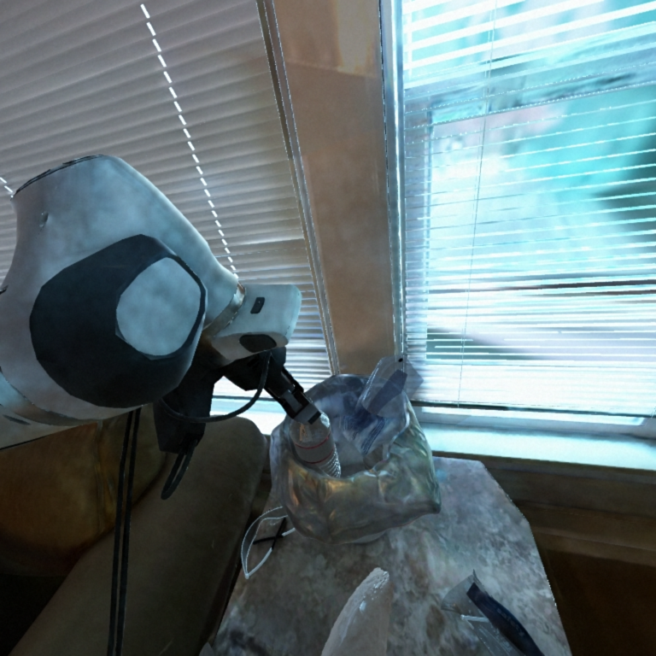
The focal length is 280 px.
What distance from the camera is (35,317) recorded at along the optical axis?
0.416ft

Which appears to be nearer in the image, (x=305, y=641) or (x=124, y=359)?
(x=124, y=359)

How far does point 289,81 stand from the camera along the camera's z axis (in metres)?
0.427

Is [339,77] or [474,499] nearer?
[339,77]

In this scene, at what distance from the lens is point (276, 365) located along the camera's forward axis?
312mm

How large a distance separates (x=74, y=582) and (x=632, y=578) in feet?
4.611

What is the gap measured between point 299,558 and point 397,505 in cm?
28.7

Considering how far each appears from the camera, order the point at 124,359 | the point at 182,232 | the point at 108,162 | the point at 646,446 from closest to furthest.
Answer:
the point at 124,359 → the point at 108,162 → the point at 182,232 → the point at 646,446

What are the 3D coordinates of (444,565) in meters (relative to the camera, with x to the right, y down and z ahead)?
(0.207, 0.423, 0.501)

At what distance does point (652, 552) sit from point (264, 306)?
1435 mm

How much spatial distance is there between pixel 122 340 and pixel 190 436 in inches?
5.32

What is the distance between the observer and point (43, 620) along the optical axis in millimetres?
407

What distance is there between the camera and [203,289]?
0.666ft

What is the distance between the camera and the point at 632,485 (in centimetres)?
74.4

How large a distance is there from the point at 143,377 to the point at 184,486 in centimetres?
52.3

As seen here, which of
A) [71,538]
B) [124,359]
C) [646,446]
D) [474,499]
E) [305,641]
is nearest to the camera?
[124,359]

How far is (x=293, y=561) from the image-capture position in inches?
21.25

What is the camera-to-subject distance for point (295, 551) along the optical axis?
0.553 m

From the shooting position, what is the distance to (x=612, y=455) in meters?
0.660

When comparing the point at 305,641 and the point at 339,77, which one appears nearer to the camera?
the point at 339,77

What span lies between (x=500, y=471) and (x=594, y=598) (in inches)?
17.85

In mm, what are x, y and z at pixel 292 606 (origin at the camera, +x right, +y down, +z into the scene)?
(-61, 479, 486)

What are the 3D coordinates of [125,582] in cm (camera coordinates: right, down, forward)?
(-16.3, 20.5, 22.7)
